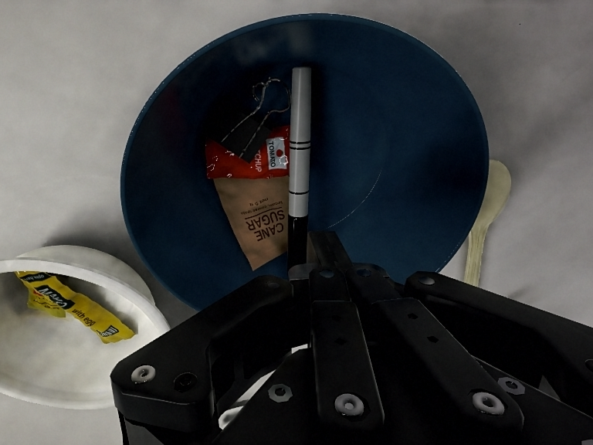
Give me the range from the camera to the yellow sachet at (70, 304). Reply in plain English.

The yellow sachet at (70, 304) sits about 263 millimeters away.

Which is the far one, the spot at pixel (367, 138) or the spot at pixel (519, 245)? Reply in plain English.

The farther one is the spot at pixel (519, 245).

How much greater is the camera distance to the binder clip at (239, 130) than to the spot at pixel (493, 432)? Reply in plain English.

Just about 146 millimeters.

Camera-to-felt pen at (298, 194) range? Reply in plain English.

Around 224 millimeters.

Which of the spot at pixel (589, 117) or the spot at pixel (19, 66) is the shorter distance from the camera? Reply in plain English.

The spot at pixel (19, 66) sits closer.

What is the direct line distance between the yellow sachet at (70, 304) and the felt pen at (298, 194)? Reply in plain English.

Best guess: 186 millimeters.

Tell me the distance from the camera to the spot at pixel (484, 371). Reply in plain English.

I'd say 82 millimeters.

